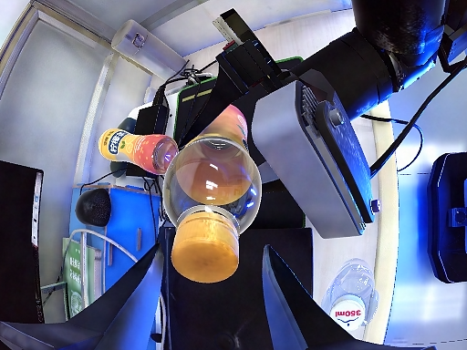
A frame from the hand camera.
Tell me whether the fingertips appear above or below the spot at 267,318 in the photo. above
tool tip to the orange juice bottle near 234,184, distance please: 36 mm
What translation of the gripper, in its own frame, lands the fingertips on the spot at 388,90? right 111 mm, up 71 mm, forward 62 mm
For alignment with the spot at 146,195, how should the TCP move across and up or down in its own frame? left 155 mm, down 149 mm
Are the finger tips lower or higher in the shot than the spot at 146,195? lower
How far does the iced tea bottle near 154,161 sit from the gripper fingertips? 291 mm
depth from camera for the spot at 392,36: 98 mm
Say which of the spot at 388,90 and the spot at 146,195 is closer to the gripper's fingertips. the spot at 388,90
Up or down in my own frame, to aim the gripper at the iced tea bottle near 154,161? down
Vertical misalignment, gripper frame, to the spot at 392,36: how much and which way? up 105 mm
